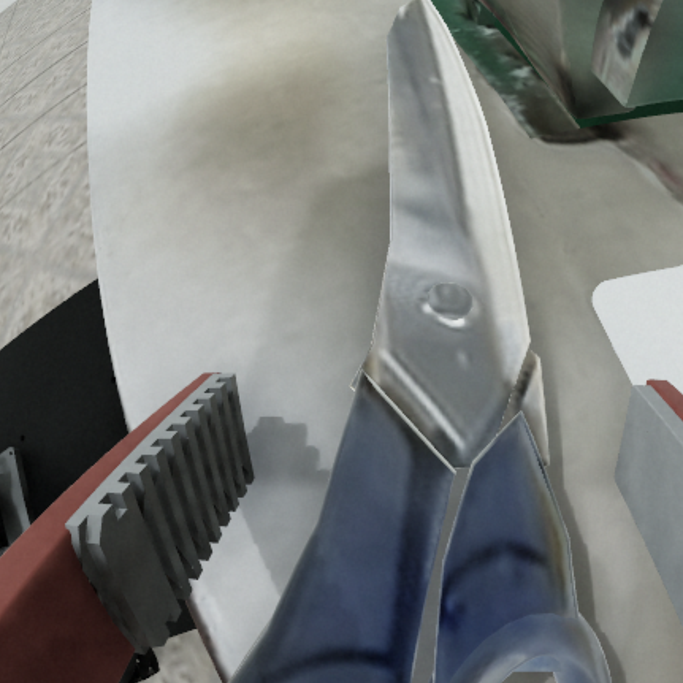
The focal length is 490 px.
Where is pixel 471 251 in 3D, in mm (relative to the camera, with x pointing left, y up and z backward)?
(-22, 16, -82)

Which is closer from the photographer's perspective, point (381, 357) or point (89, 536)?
point (89, 536)

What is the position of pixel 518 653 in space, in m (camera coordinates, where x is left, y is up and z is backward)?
(-0.024, -0.044, -0.057)

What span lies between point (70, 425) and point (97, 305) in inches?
7.45

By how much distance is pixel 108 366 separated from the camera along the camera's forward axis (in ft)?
2.28

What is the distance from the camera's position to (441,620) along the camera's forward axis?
6.3 cm

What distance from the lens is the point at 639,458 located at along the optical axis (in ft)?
0.20

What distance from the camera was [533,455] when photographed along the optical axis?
0.223 feet

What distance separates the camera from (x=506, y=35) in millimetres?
126

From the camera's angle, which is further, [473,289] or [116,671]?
[473,289]

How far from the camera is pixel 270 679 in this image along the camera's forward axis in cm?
6.4

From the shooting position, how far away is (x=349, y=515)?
68 millimetres

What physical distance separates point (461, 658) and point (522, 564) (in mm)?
17

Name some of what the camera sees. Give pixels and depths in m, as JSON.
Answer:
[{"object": "blue handled scissors", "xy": [422, 420], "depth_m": 0.075}]

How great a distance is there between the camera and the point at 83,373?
703 mm

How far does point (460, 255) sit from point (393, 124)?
0.03 m

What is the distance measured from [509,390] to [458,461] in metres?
0.01

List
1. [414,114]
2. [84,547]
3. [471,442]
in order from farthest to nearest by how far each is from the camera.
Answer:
[414,114] → [471,442] → [84,547]
